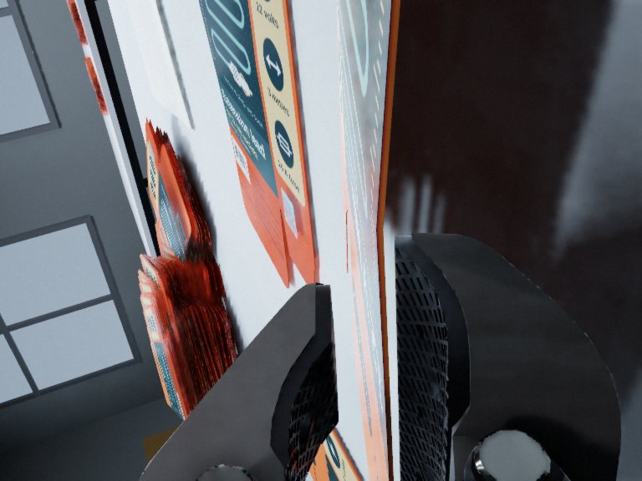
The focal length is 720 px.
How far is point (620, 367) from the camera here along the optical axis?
14.9 centimetres

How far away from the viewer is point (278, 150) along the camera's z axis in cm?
36.1

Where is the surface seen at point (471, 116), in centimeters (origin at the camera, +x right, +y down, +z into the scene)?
(3.7, -3.0, 17.7)

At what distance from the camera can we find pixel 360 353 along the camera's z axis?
8.82 inches

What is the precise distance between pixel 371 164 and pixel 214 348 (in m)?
0.73

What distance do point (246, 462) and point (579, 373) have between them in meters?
0.04

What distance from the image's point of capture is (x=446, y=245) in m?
0.10

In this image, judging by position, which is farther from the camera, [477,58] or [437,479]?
[477,58]

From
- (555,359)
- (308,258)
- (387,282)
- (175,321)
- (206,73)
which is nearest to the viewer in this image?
(555,359)

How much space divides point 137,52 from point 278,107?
0.69 m

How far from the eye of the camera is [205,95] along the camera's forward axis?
0.54 metres

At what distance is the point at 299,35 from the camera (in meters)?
0.28

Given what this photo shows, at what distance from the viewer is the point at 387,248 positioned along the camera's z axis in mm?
262

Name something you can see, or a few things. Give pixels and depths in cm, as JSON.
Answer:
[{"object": "flat orange box", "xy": [242, 32], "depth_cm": 35.0}, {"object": "white paper sheet", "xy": [164, 82], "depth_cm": 75.4}]

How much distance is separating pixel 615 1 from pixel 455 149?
0.238ft

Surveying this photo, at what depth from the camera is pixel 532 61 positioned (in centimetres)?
14.7

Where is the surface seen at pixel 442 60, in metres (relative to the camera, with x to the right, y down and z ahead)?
(0.031, -0.045, 0.182)

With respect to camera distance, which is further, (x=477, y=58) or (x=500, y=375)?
(x=477, y=58)
